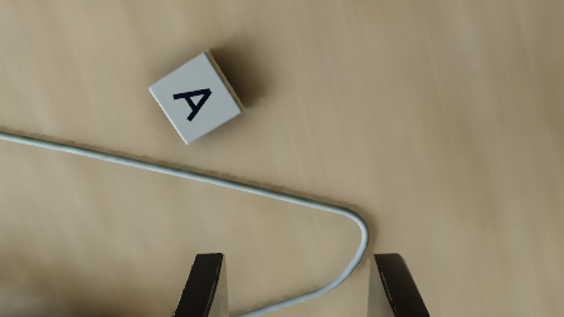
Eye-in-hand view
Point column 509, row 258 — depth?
0.154 m
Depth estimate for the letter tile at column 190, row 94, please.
0.136 m
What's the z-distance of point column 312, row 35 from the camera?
0.138 m
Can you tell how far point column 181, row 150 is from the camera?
0.147 m
